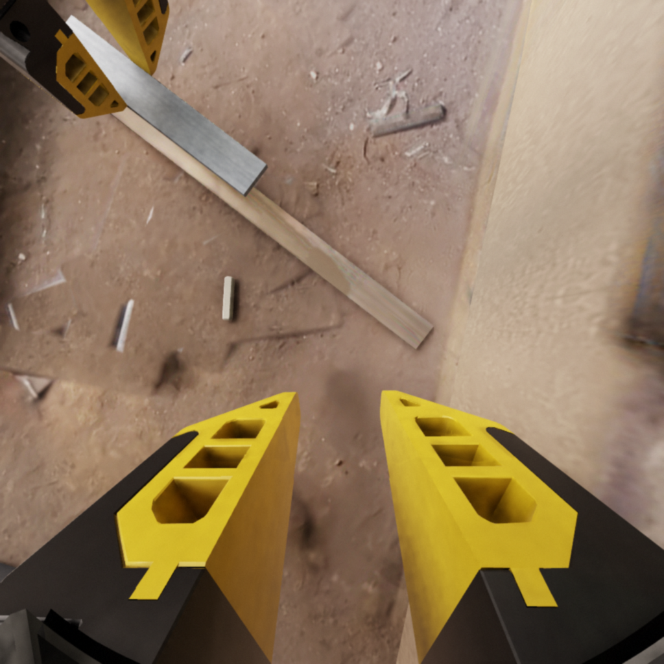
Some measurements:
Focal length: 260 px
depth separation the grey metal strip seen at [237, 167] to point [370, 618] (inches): 2
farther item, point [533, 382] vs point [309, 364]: point [309, 364]
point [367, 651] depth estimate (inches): 8
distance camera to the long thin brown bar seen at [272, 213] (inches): 8
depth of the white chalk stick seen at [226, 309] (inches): 8
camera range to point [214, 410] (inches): 8
